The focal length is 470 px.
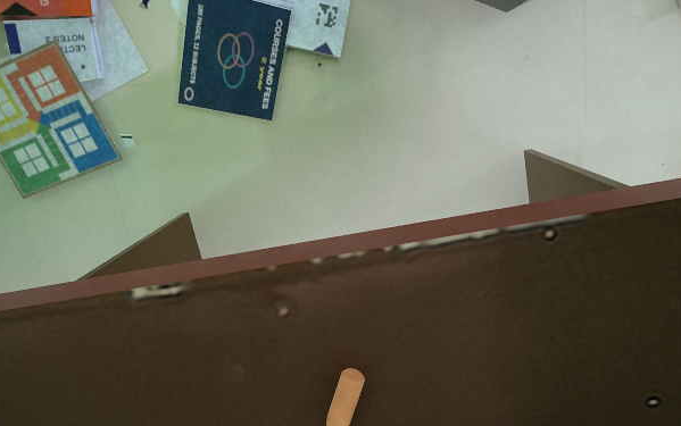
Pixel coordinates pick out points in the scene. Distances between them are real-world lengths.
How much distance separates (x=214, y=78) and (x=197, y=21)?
137 mm

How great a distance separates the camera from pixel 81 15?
1.089 metres

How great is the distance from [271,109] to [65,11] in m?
0.518

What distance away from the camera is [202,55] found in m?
1.128

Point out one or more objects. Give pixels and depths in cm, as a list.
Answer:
- white textbook (39, 32): 111.2 cm
- coloured game board (60, 131): 116.7 cm
- dark blue brochure (250, 42): 111.0 cm
- light orange rounded stick (349, 378): 12.5 cm

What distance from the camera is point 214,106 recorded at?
45.55 inches

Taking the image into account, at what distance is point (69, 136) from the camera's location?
1.169 metres

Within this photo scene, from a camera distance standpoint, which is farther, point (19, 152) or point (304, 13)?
point (19, 152)

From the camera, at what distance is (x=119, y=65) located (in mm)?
1151

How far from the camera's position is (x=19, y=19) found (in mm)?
1128

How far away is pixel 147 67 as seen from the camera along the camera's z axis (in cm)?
114.8

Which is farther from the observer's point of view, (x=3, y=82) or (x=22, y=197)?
(x=22, y=197)

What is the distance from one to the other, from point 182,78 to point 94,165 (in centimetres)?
31.3

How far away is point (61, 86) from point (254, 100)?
464 mm

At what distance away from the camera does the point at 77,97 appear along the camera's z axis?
114.2 centimetres

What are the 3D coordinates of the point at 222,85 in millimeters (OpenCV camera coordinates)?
(-290, -312, 1142)

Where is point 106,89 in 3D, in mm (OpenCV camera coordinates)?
(-584, -309, 1169)

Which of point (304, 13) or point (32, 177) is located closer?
point (304, 13)
